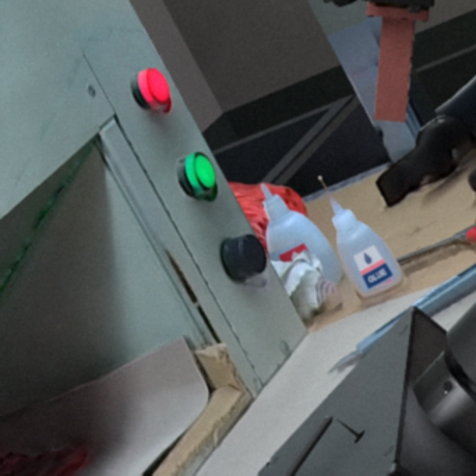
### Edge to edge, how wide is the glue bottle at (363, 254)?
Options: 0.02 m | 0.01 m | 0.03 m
0.03 m

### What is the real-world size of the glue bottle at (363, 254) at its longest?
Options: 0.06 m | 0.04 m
0.06 m

